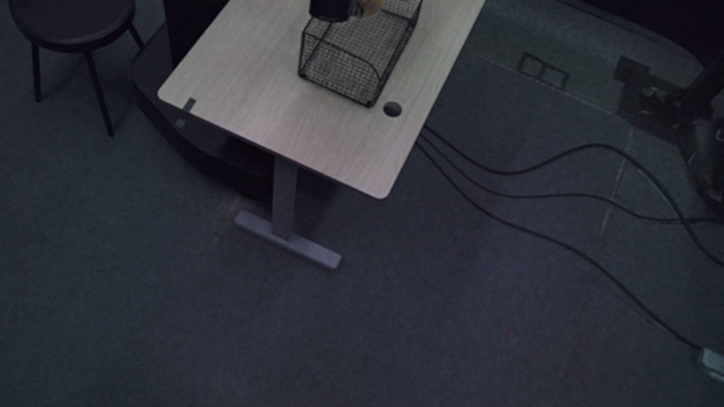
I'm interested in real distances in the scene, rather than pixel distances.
distance between pixel (278, 159) and pixel (230, 163) = 0.30m
distance the black wire basket near (412, 25) to pixel (230, 185) = 0.74m
farthest of the black wire basket near (412, 25) and pixel (230, 185) = Pixel (230, 185)
point-to-point distance pixel (583, 253)–pixel (537, 195) = 0.25m
